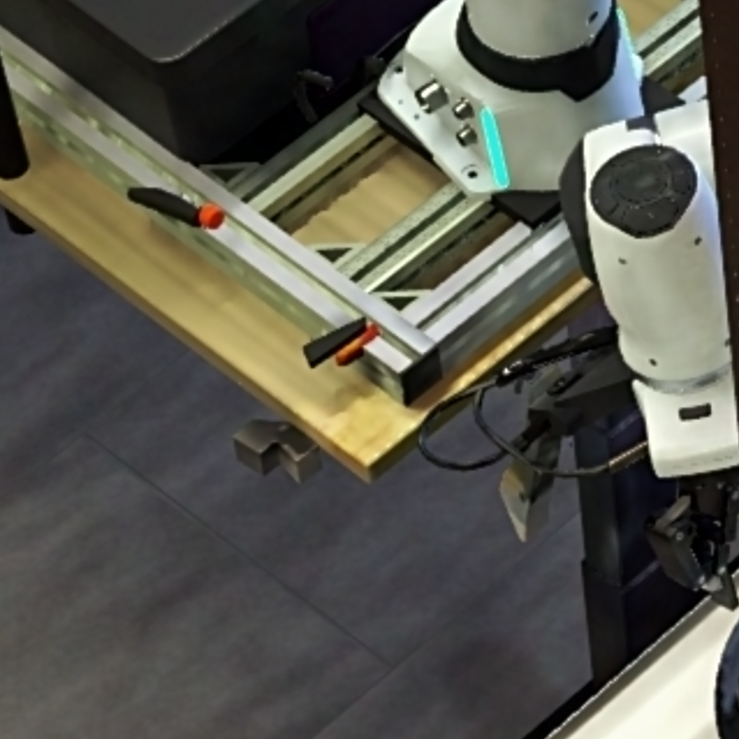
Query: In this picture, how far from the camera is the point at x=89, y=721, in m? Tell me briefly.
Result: It's roughly 4.04 m from the lens.
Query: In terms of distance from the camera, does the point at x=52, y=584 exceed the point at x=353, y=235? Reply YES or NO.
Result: YES
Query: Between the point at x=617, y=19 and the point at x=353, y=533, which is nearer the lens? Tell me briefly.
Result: The nearer one is the point at x=617, y=19.
